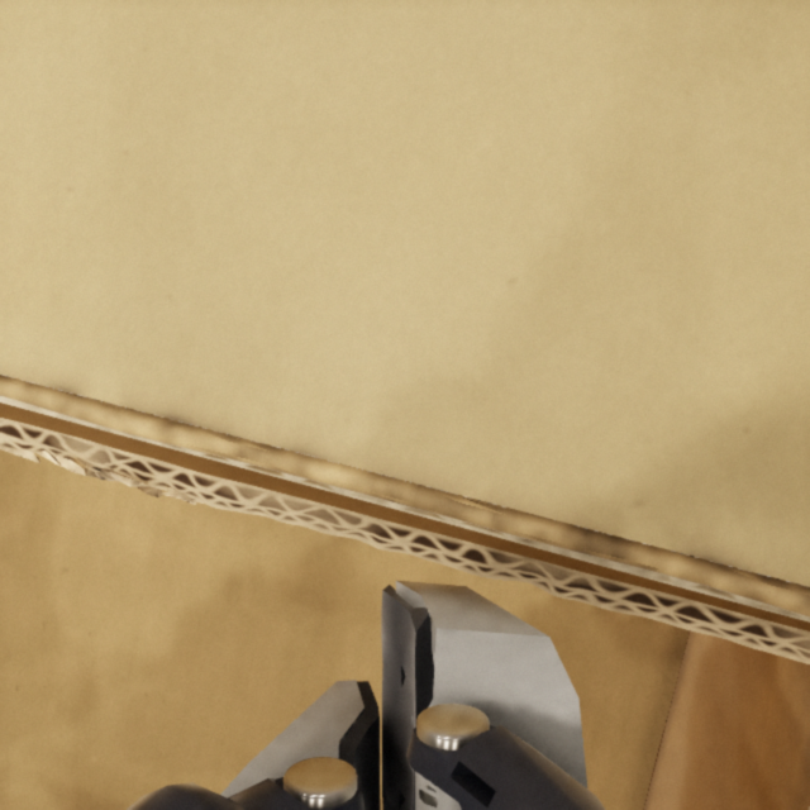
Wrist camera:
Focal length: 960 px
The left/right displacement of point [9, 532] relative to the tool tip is 0.13 m left.
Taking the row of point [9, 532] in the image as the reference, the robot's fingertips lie below it.
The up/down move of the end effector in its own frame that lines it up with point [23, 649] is 0.05 m down.
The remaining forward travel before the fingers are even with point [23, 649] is 0.15 m.
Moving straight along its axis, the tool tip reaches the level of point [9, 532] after 0.15 m.
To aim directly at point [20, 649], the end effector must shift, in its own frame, down.
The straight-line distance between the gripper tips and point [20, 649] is 0.20 m.
